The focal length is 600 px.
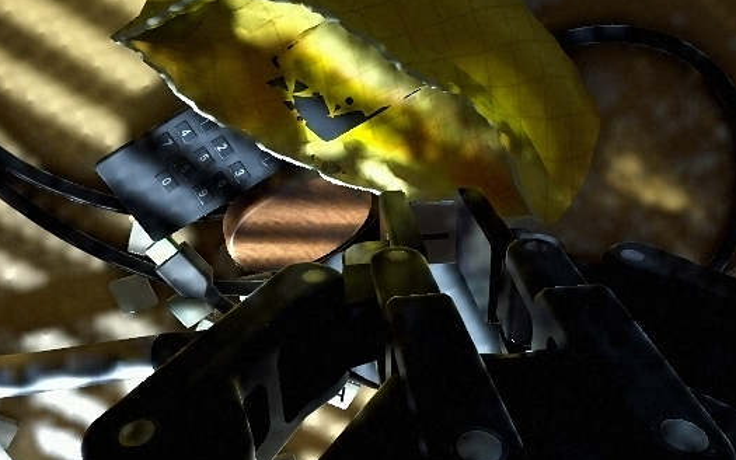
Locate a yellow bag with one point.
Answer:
(491,117)

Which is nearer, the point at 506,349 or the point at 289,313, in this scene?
the point at 289,313

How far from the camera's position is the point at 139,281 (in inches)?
11.86

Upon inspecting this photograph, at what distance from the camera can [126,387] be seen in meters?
0.33

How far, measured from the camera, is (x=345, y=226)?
286 mm

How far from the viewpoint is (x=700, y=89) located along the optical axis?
0.30 metres

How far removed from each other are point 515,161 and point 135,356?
0.653ft

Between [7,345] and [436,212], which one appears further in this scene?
[7,345]

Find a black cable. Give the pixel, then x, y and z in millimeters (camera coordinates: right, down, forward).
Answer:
(182, 272), at (-88, 20, 282)

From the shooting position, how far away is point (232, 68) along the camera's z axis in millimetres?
241

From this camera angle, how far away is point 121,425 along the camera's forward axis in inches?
3.30

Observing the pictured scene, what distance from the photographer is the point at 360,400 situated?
1.157ft

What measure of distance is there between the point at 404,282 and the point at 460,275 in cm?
16.1

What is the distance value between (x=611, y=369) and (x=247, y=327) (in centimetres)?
5.9

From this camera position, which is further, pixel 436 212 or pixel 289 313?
pixel 436 212

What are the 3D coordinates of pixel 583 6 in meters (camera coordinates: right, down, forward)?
(0.098, -0.102, 0.273)

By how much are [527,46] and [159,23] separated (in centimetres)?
14.2

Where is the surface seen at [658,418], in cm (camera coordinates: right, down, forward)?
(3.7, 2.4, 7.8)

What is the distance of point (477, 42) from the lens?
0.771ft
